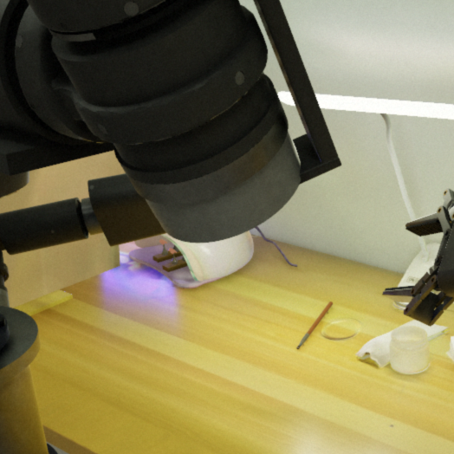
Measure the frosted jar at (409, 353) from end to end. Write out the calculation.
Actual size ≈ 6.6 cm
Edges: (409, 325), (409, 373)
Size in the image = 373 − 325 = 48 px
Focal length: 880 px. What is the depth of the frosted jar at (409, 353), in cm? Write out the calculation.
Distance from the camera = focal length × actual size / size in the image = 880 × 6.6 / 48 = 121.0 cm
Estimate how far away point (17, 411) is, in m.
0.822
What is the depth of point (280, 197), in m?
0.499
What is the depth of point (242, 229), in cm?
49.5
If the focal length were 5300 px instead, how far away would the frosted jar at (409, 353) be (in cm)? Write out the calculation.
Distance from the camera = focal length × actual size / size in the image = 5300 × 6.6 / 48 = 728.8 cm
